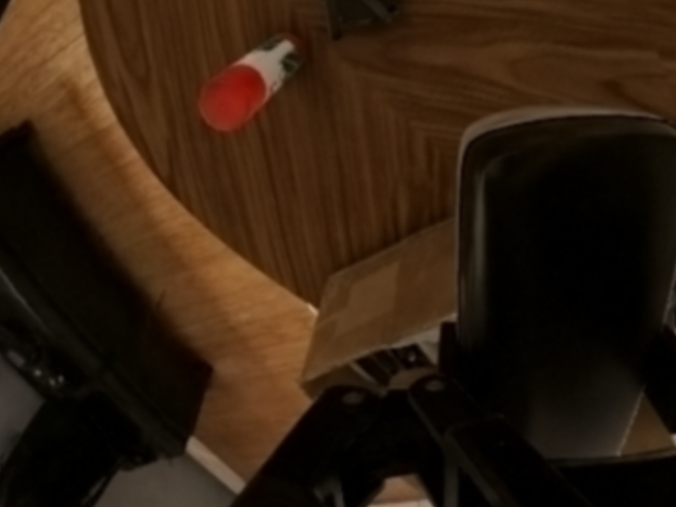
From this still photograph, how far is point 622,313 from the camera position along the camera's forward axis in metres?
0.116

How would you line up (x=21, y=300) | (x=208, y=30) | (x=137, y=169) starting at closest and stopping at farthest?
(x=208, y=30), (x=21, y=300), (x=137, y=169)

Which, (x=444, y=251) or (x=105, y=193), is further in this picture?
(x=105, y=193)

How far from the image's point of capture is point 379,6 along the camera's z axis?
27.0 centimetres

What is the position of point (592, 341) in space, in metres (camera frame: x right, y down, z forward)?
(0.064, 0.023, 0.120)

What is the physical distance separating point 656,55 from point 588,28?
0.162 ft

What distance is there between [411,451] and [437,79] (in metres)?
0.251

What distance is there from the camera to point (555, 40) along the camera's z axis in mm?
279

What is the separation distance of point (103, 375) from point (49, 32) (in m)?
1.057

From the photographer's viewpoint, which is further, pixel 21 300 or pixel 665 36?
pixel 21 300

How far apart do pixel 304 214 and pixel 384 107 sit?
103 mm

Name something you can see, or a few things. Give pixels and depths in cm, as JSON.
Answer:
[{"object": "glue stick", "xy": [276, 58], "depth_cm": 27.1}, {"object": "rucksack", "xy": [49, 483], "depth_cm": 138.0}]

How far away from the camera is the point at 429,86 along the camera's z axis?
12.33 inches

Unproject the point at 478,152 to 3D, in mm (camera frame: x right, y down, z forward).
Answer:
(29, -21, 106)

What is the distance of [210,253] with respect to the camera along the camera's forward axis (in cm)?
170.4

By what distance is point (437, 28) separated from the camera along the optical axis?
0.955ft

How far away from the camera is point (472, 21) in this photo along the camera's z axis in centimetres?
28.4

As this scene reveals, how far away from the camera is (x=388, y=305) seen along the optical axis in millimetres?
325
